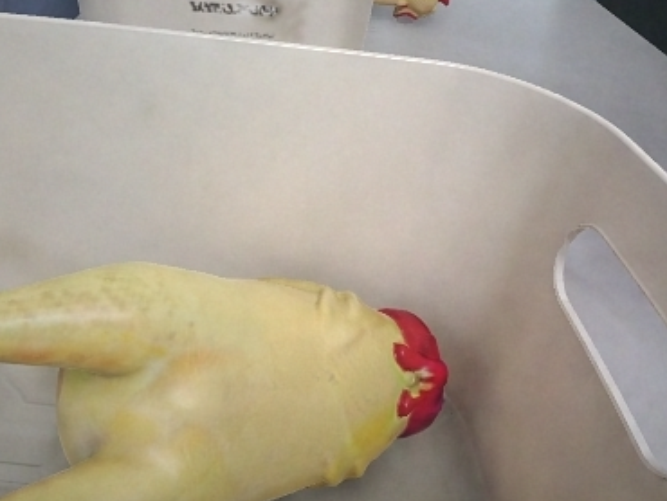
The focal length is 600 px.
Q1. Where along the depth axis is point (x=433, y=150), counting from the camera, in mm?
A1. 216 mm

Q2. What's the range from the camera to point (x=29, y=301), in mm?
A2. 153 mm

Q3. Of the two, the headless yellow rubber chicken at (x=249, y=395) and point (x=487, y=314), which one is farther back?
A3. point (x=487, y=314)

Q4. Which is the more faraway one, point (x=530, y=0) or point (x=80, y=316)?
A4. point (x=530, y=0)

